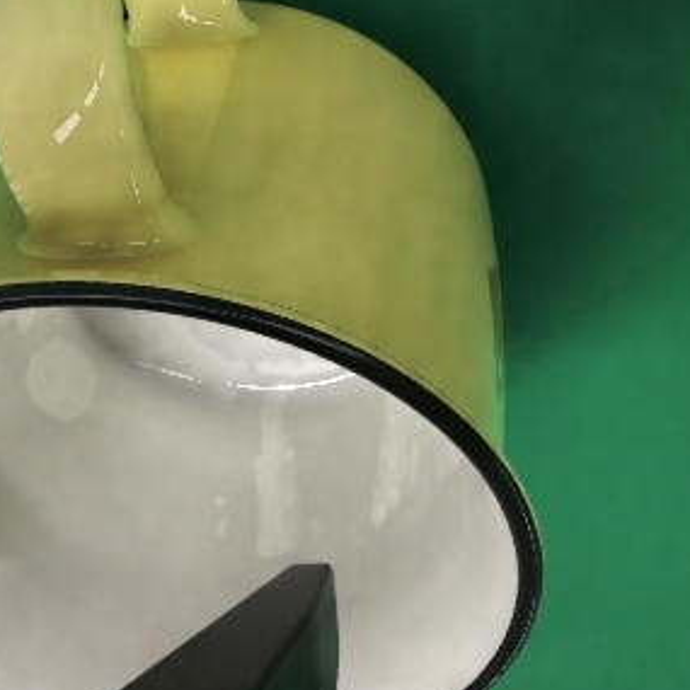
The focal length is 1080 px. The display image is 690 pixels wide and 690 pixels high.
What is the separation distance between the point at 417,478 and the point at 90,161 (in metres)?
0.093

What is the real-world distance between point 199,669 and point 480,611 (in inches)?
2.84

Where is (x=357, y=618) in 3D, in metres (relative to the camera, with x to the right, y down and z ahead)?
(0.002, 0.044, 0.172)

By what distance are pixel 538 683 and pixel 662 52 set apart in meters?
0.189

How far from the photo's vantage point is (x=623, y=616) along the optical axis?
274 mm

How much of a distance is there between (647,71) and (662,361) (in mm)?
66

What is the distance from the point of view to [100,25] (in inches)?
4.15

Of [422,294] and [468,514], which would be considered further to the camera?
[468,514]

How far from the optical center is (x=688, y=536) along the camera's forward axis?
0.831ft

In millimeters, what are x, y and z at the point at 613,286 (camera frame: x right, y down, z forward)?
(53, -11, 208)

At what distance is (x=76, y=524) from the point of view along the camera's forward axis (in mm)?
186

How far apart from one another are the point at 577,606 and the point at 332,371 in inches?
4.13

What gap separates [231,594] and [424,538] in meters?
0.037

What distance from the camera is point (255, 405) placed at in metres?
0.218

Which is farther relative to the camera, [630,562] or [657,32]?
[630,562]

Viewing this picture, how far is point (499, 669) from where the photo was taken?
5.63 inches

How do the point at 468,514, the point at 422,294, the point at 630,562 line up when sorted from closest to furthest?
the point at 422,294 < the point at 468,514 < the point at 630,562

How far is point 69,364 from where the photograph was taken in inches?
7.97

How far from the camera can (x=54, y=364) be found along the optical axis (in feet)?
0.653

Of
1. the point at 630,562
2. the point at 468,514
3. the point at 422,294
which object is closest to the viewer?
the point at 422,294

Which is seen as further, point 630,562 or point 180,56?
point 630,562

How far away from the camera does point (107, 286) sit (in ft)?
0.349

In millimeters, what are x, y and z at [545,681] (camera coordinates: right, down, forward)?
(56, 94, 298)
